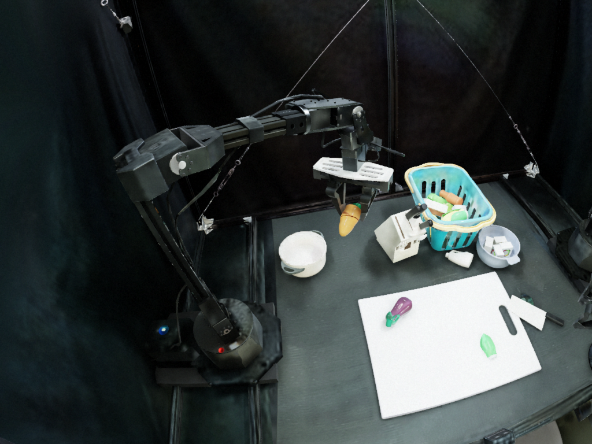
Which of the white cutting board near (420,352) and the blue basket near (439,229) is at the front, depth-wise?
The white cutting board
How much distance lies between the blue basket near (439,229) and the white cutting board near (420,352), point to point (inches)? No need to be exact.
About 11 in
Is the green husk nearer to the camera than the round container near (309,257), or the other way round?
The green husk
